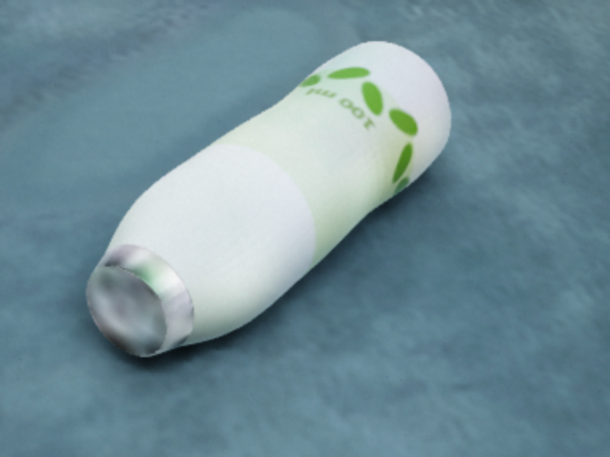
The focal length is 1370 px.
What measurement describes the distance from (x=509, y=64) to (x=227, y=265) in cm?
17.4

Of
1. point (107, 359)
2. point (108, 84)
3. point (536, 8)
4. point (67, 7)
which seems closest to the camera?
point (107, 359)

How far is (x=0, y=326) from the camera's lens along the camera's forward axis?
293mm

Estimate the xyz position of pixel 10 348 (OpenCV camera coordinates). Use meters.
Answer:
(-0.062, 0.025, 0.289)

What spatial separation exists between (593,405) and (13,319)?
0.13 m

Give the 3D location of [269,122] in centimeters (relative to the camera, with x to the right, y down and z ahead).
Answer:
(-0.8, -2.5, 31.8)

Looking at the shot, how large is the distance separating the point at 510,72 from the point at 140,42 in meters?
0.12

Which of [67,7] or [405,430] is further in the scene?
[67,7]

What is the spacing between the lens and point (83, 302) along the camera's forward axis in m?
0.30

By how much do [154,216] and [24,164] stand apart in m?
0.06

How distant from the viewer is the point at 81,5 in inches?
15.75

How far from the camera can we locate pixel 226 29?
0.41m

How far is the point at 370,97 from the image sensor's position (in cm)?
33.6

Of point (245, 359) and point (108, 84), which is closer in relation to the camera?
point (245, 359)

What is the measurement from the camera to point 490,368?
12.46 inches

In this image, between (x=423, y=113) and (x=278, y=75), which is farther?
(x=278, y=75)

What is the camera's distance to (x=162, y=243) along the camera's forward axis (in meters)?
0.28

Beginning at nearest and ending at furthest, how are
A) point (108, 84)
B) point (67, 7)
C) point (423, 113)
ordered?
point (423, 113) < point (108, 84) < point (67, 7)

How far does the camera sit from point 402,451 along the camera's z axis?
0.29 m

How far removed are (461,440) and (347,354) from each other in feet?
0.11

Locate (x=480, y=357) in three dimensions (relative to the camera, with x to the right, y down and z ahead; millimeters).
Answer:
(41, 30, 319)

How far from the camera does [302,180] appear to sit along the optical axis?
0.31 metres
